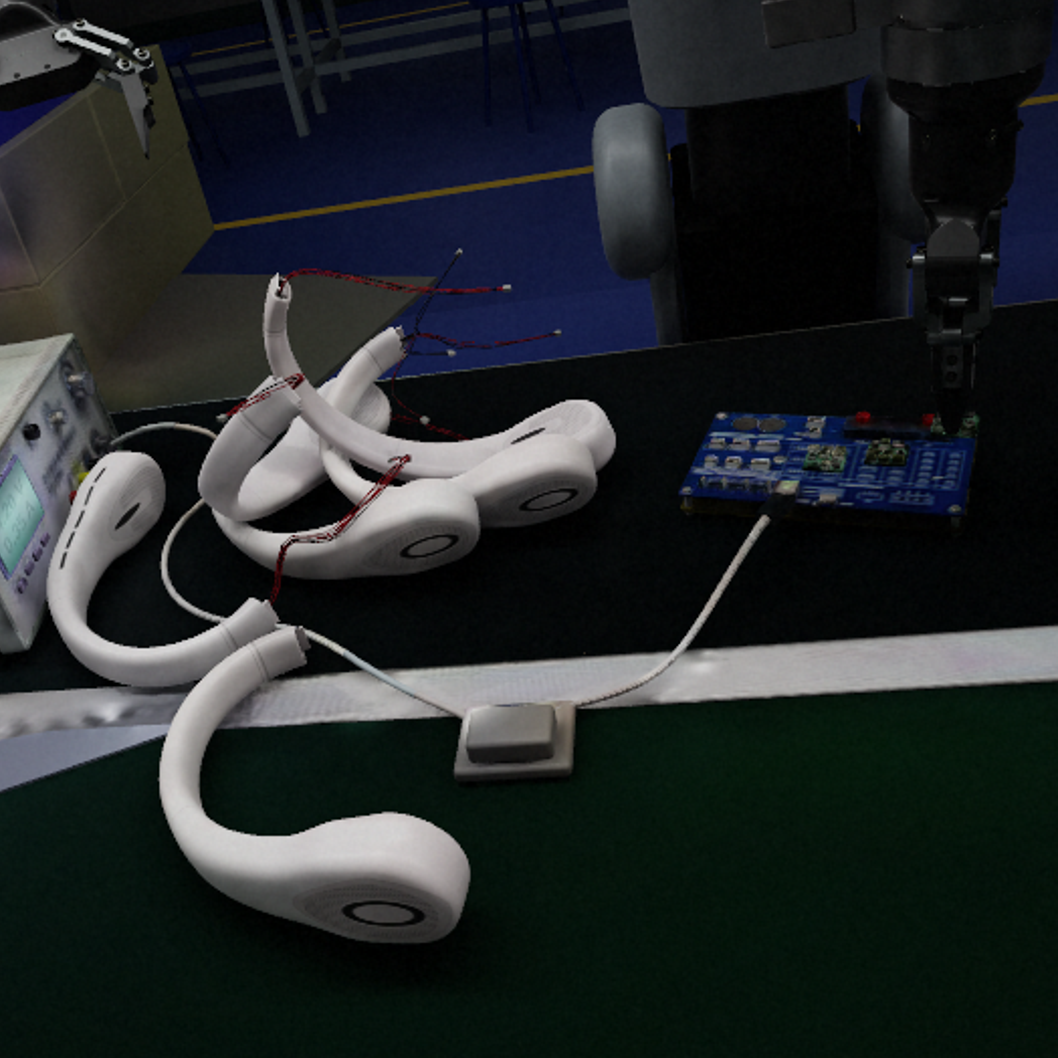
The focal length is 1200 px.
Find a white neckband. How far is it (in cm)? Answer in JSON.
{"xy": [513, 491], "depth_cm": 74.5}
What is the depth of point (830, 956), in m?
0.484
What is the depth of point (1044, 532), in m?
0.677
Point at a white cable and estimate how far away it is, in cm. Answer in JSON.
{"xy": [776, 511], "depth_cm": 69.9}
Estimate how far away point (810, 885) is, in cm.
51.4
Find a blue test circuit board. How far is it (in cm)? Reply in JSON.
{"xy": [861, 495], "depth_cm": 71.1}
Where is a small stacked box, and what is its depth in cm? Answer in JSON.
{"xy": [532, 739], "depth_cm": 59.0}
